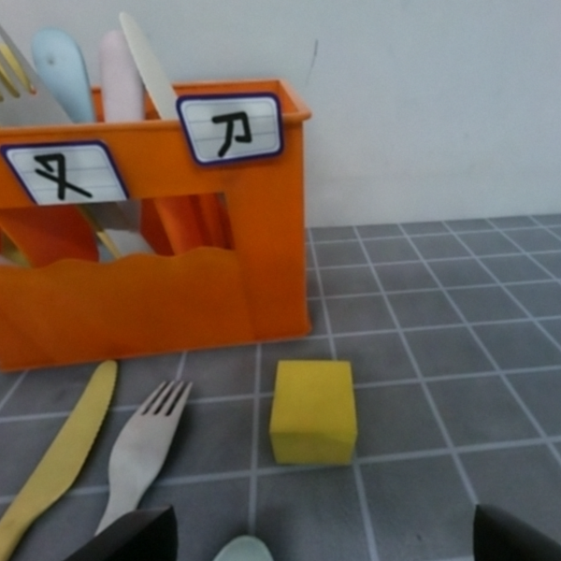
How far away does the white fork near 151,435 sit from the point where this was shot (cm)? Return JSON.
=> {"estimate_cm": 13.7}
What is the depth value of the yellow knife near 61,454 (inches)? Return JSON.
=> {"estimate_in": 5.7}
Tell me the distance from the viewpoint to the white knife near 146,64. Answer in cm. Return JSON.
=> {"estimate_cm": 14.8}
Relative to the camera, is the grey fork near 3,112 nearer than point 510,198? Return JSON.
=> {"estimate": true}
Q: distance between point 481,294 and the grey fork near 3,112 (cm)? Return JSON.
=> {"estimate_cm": 28.8}
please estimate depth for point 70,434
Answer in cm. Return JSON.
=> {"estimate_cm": 15.2}
